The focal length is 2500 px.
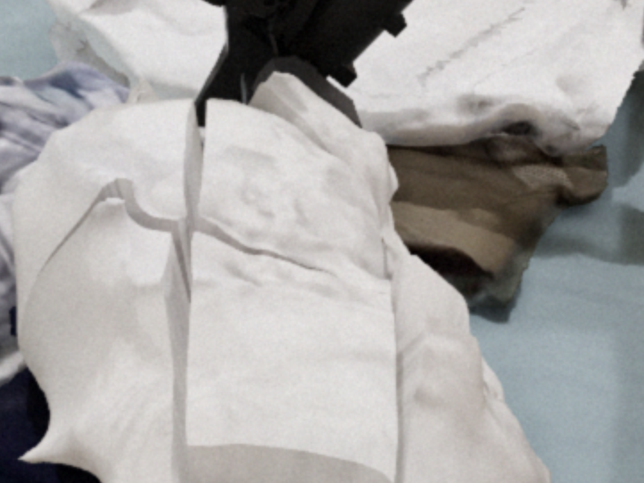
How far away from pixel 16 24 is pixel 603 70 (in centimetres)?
40.5

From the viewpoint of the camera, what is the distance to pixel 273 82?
4.133 ft

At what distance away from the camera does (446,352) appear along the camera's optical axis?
1.130m

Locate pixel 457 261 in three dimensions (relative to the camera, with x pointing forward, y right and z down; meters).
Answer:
(1.393, 0.075, 0.011)

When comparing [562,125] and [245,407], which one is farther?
[562,125]

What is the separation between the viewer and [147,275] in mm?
1112

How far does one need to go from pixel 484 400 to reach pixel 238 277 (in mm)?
127

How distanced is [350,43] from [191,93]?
176 millimetres

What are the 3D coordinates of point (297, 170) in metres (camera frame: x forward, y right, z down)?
(1.212, -0.012, -0.035)

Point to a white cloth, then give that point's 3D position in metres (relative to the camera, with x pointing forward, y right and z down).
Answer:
(141,335), at (1.108, -0.080, 0.042)

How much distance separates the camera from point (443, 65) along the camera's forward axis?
1.559m

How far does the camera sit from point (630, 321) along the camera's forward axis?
139.2 centimetres

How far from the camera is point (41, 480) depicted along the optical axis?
1.175m

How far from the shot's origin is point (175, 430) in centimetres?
108.9

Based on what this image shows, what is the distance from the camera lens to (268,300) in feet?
3.692

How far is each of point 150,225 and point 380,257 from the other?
122mm
